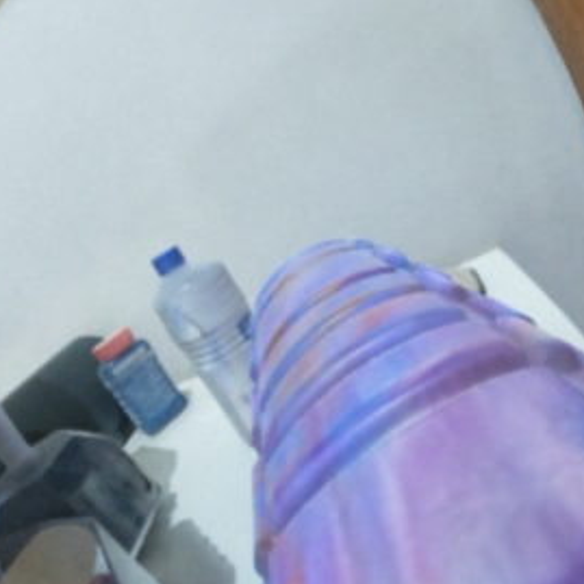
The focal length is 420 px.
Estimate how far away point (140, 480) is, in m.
0.306
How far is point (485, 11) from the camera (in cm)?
31.5
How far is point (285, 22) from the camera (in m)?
0.376
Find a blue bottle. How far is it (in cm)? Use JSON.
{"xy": [137, 370], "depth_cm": 47.6}
